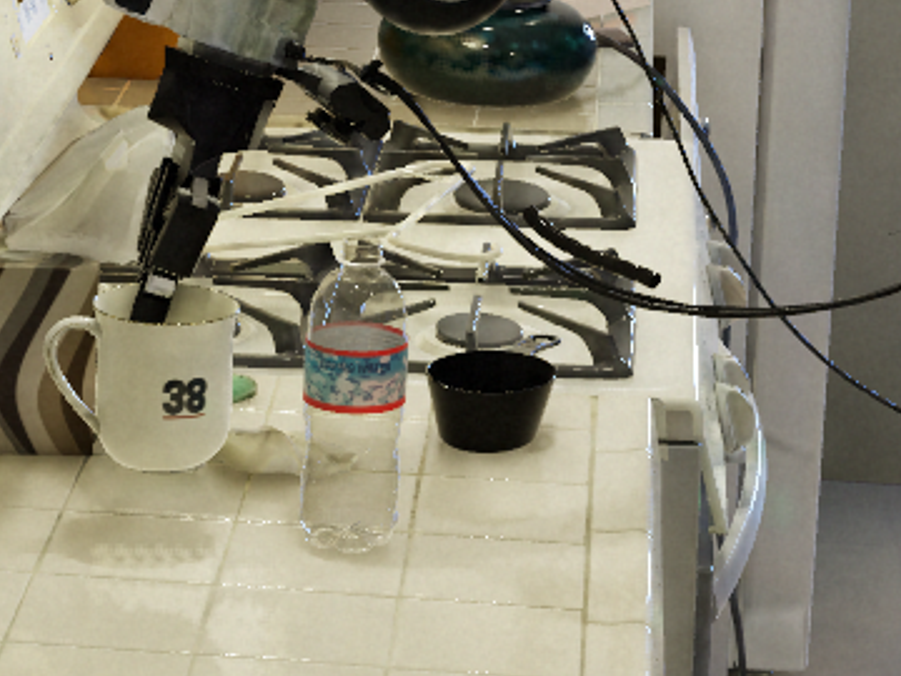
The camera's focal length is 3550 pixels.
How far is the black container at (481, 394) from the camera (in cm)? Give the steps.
Physical size ~ 8.3 cm
Edge pixels: (433, 413), (552, 385)
Size in pixels = sqrt((552 - 433)**2 + (413 - 385)**2) = 122 px
Distance from the camera = focal length * physical size / size in pixels = 3550 * 8.3 / 122 = 241.5 cm
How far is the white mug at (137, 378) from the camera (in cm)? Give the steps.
Physical size ~ 10.9 cm
Edge pixels: (53, 378), (232, 378)
Size in pixels = 232 - 53 = 179 px
Distance from the camera = focal length * physical size / size in pixels = 3550 * 10.9 / 179 = 216.2 cm
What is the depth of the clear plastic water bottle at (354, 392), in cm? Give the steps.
Physical size ~ 19.7 cm
Edge pixels: (349, 552), (360, 235)
Size in pixels = sqrt((360 - 349)**2 + (552 - 235)**2) = 317 px
Distance from the camera = focal length * physical size / size in pixels = 3550 * 19.7 / 317 = 220.6 cm
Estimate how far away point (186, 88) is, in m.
2.164
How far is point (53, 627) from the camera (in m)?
2.077
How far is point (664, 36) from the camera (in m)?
3.970
